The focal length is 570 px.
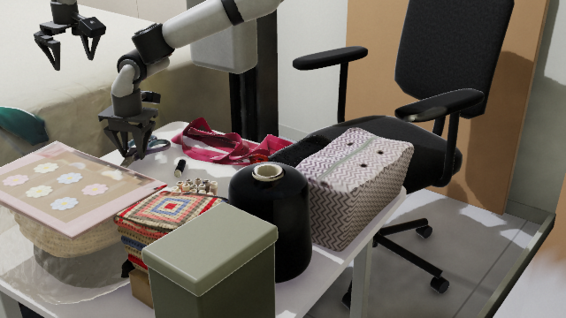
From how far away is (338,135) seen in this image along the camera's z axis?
190.3cm

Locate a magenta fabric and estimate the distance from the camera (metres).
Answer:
[221,143], 1.256 metres

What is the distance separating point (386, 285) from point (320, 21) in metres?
1.262

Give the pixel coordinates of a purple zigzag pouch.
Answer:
(355,181)

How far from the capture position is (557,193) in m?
2.184

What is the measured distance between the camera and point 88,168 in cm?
88.5

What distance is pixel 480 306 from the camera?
1851 mm

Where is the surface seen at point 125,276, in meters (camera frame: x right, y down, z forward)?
(-0.229, 0.170, 0.819)

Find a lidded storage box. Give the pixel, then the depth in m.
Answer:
(190,255), 0.638 m

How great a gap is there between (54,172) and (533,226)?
1952 mm

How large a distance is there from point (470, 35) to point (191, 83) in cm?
87.6

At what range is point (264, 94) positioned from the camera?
1.592m

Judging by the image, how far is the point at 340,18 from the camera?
8.256 feet

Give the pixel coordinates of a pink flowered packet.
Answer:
[71,195]

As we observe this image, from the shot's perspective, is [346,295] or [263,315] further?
[346,295]

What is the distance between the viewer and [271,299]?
0.731 meters

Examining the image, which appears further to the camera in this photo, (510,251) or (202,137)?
(510,251)

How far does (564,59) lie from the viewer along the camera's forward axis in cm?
199.0

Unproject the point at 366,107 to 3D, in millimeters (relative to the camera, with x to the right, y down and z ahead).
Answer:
(378, -234, 2557)

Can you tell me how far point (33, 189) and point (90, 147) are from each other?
2.483ft

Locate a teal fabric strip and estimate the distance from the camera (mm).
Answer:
(19, 119), 1372 mm

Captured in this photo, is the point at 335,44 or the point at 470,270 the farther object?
the point at 335,44
